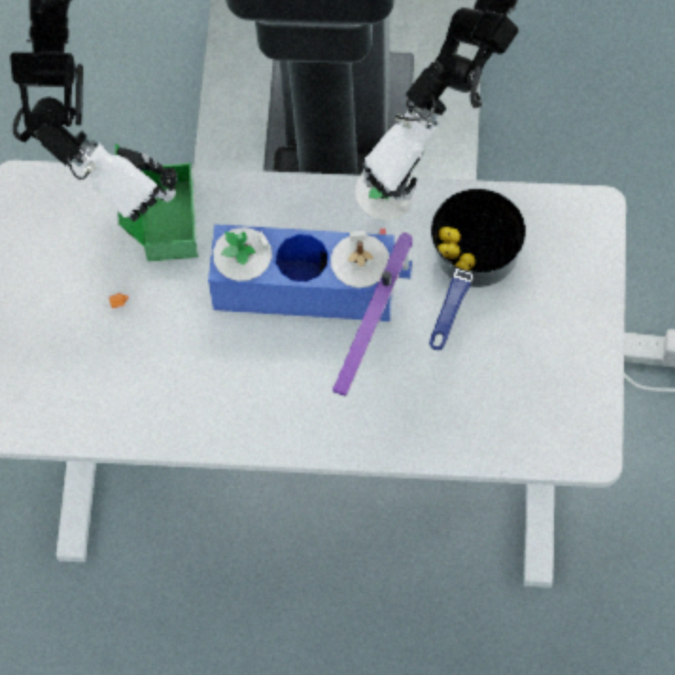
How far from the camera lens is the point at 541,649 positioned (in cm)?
468.6

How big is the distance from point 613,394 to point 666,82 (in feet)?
4.37

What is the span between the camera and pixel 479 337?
163.98 inches

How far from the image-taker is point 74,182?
431.3 cm

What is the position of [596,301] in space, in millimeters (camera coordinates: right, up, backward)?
(478, 66, -4189)

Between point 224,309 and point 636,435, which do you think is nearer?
point 224,309

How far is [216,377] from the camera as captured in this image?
4145 millimetres

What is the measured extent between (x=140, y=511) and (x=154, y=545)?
0.268 ft

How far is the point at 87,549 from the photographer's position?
4796mm

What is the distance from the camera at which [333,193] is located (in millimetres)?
4291

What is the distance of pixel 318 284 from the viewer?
4.07 m

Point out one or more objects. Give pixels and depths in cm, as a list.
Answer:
- pot (500, 218): 425.3 cm
- green plant (254, 250): 405.8 cm
- power strip (651, 345): 491.3 cm
- blue box (312, 292): 408.8 cm

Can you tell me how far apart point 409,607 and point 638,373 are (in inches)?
28.60

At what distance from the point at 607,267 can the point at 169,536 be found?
46.24 inches

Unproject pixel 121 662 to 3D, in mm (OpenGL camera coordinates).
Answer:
(-443, -669, -4695)

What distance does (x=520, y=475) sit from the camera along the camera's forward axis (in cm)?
405.5
